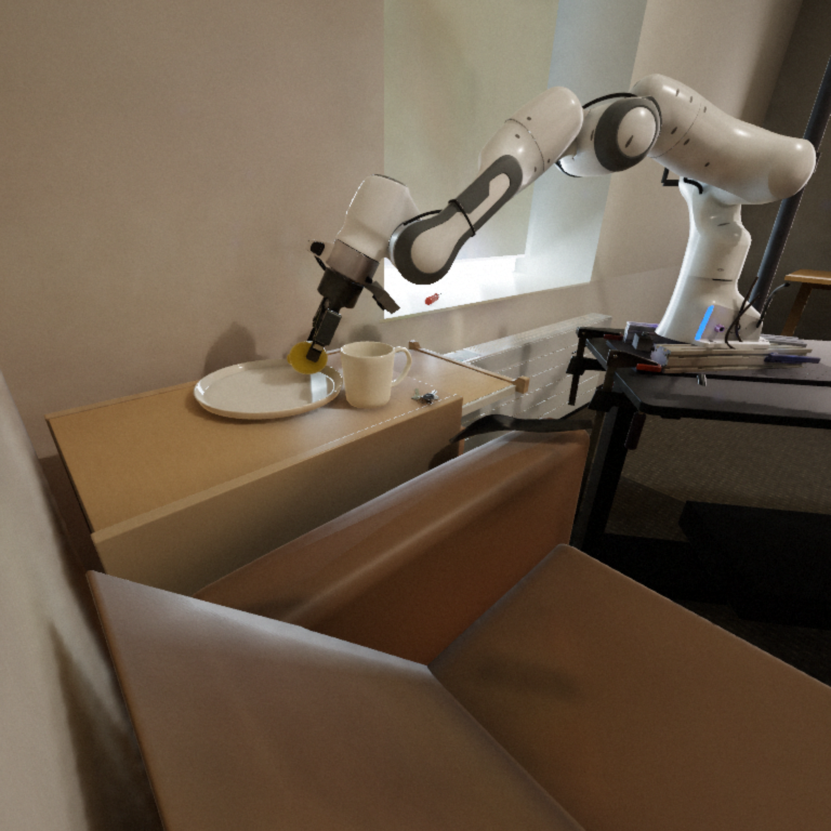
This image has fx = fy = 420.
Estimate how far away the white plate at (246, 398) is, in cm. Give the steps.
Physical size ≈ 25.8 cm
Edge pixels: (193, 393), (342, 384)
Apparent size = √((342 - 193)² + (393 - 384)²) = 149 px
Depth = focal length × physical size / apparent size = 420 × 25.8 / 149 = 72.7 cm
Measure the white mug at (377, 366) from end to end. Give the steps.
Physical size ≈ 12.0 cm
Edge pixels: (374, 342), (382, 405)
Apparent size = √((382 - 374)² + (405 - 342)²) = 64 px
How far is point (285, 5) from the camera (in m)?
0.809
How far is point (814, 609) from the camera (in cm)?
104.4
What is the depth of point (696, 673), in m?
0.606
